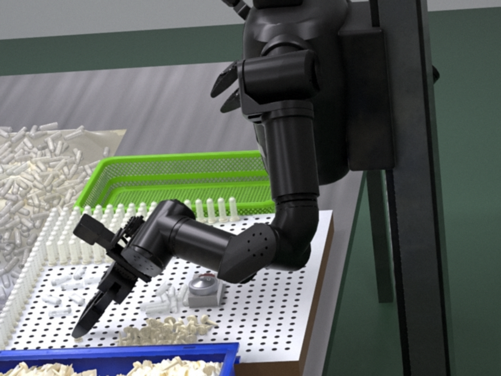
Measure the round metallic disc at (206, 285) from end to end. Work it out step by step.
True size ≈ 5.9 cm
Opposite edges: (188, 285), (218, 285)
Size in pixels = 218 - 188 = 30 px
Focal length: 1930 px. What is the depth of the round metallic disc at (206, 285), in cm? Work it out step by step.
Depth = focal length × true size / size in pixels = 1930 × 5.9 / 30 = 379.6 cm
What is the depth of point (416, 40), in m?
3.520
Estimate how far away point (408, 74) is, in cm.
354.9
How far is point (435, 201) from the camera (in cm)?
364.9
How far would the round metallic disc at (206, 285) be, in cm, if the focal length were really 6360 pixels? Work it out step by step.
Depth = focal length × true size / size in pixels = 6360 × 5.9 / 30 = 1250.8 cm
